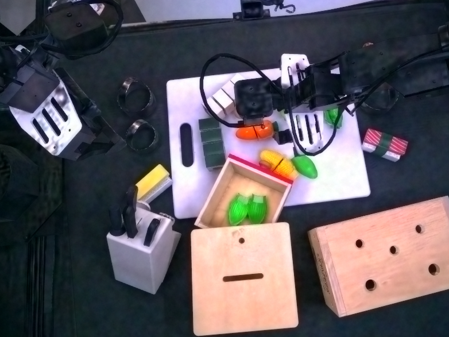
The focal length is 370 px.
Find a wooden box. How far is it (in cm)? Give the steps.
Position in the image: (340, 266)
Edges: (380, 211), (404, 300)
Size in pixels = √((404 - 380)² + (300 - 211)²) = 92 px
Real size ≈ 12.7 cm
Depth = focal length × real size / size in pixels = 370 × 12.7 / 92 = 51.1 cm
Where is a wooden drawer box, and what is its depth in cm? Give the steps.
Position in the image: (238, 290)
Edges: (237, 225), (246, 331)
Size in pixels = √((246 - 237)² + (331 - 225)²) = 106 px
Real size ≈ 15.1 cm
Depth = focal length × real size / size in pixels = 370 × 15.1 / 106 = 52.7 cm
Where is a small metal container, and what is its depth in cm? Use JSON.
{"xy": [149, 150], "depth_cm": 68.5}
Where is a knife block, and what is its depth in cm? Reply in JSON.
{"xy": [129, 254], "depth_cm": 54.6}
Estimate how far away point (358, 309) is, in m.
0.516
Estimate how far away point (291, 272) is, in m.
0.545
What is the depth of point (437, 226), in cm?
54.3
